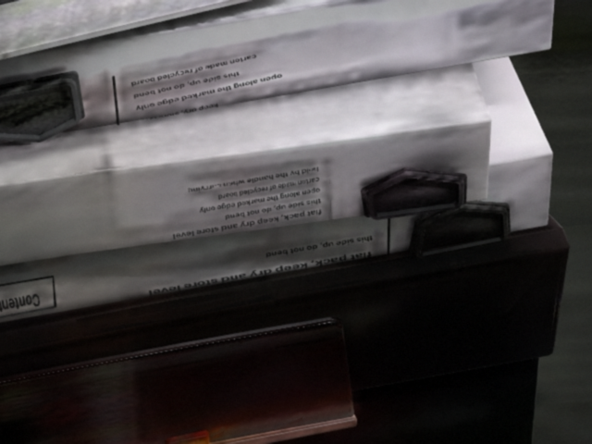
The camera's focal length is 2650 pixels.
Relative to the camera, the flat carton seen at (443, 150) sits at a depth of 119.1 cm.
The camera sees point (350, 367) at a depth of 130.1 cm.
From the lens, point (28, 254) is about 118.8 cm away.
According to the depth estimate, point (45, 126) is 117.3 cm from the camera.
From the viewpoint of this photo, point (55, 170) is 116.2 cm away.
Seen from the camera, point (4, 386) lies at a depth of 123.9 cm.
